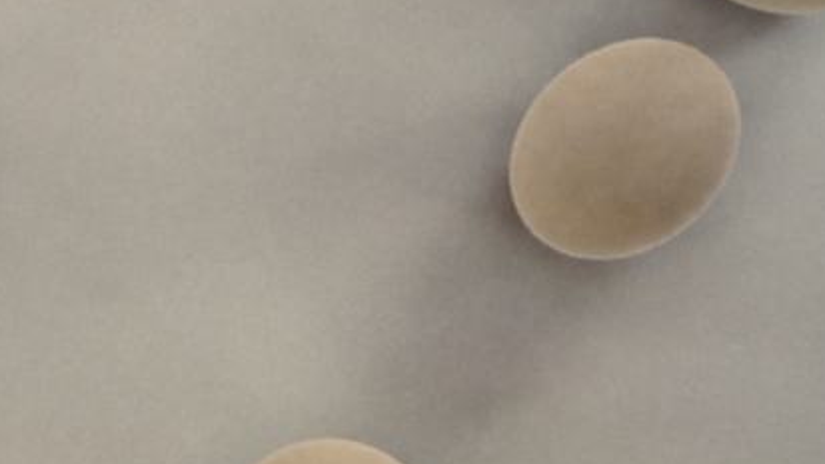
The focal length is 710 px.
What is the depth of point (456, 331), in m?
0.162
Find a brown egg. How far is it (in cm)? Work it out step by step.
Position in the image: (638, 185)
Endpoints: (537, 236), (712, 60)
Apparent size = √((712 - 537)² + (236 - 60)²) = 248 px
Actual size ≈ 4.6 cm
Depth = focal length · actual size / apparent size = 710 · 4.6 / 248 = 13.2 cm
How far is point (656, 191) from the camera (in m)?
0.130
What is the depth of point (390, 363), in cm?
16.1
